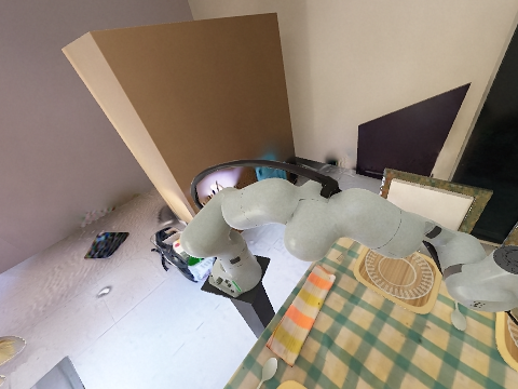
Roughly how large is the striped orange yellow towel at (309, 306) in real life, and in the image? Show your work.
True span: about 32.5 cm
Edges: (278, 356), (330, 273)
Span in pixels = sqrt((330 - 278)^2 + (356 - 273)^2) = 98 px
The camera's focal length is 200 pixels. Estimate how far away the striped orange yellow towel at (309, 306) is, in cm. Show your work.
Distance = focal length * true span / span in pixels = 200 * 32.5 / 98 = 66.3 cm
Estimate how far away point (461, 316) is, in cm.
64.2
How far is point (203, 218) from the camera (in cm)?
57.5
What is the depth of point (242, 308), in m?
0.967
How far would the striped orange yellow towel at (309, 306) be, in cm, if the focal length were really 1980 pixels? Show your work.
Distance = focal length * true span / span in pixels = 1980 * 32.5 / 98 = 656.6 cm
